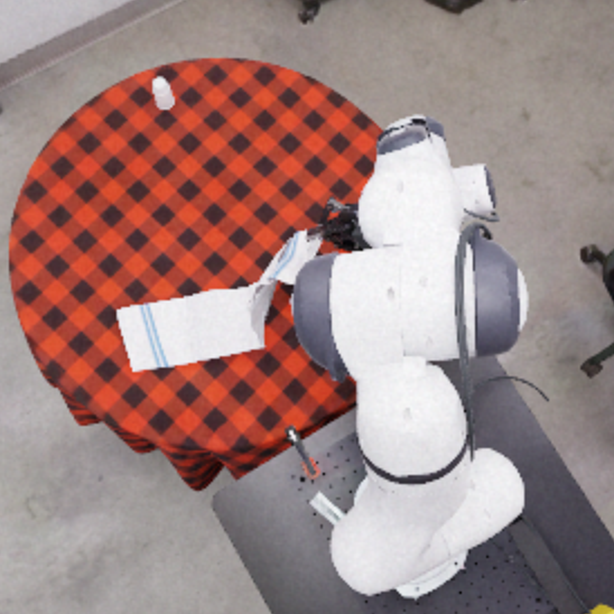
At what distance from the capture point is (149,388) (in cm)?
135.3

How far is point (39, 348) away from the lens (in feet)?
4.522

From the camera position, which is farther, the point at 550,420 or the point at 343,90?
the point at 343,90

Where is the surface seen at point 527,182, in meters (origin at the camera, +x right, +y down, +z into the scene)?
(0.811, -0.449, 2.277)

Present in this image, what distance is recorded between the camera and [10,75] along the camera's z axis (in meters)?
2.356

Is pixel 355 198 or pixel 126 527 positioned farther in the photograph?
pixel 126 527

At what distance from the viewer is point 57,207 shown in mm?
1461

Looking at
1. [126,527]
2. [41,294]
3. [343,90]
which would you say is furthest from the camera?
[343,90]

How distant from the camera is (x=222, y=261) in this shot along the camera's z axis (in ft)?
4.674

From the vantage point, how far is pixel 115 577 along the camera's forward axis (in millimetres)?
1948

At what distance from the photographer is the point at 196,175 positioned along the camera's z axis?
4.848ft

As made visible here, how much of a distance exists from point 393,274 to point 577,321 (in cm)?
182.3

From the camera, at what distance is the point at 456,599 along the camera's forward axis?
1.075 m

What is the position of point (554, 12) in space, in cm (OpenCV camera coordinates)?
(96.7, -113.4, 245.8)

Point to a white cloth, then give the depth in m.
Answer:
(189, 341), 1.367 m

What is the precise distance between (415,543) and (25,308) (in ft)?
3.466

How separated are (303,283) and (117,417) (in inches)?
35.32

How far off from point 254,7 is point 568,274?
1522 mm
